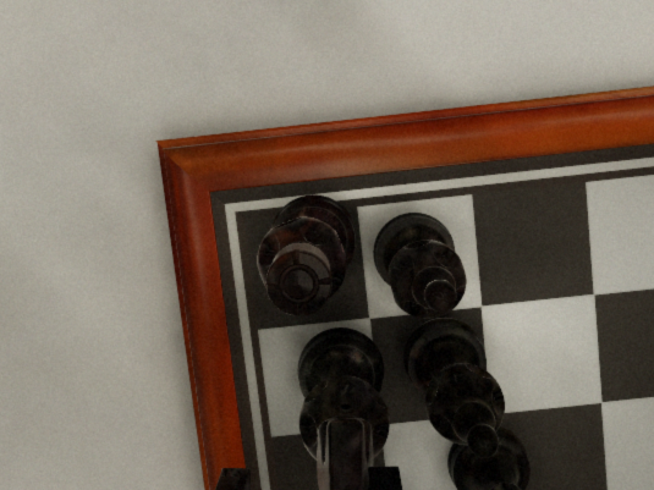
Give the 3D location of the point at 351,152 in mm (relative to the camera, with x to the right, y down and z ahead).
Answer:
(8, -32, 222)

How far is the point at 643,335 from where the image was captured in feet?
0.751

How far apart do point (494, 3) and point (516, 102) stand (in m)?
0.038

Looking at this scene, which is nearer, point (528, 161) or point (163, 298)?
point (528, 161)

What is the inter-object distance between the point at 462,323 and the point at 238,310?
0.077 m

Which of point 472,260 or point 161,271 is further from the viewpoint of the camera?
point 161,271

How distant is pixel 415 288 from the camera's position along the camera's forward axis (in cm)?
17.2

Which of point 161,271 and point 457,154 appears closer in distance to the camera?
point 457,154

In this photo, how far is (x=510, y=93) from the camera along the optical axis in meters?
0.235

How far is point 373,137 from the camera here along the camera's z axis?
8.73 inches

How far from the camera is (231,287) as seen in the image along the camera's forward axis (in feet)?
0.756

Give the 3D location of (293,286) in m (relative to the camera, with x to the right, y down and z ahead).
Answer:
(-0.007, 0.009, 0.150)

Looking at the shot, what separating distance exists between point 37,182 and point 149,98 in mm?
53

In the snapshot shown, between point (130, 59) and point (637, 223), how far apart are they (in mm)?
188

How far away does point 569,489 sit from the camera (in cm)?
23.8

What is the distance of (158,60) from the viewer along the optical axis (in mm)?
237

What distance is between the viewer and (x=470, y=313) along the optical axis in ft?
0.753

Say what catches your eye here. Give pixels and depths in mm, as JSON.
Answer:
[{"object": "black pawn", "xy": [470, 406], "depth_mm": 177}, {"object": "black rook", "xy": [315, 242], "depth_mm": 178}, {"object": "black knight", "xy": [333, 431], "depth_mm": 151}]
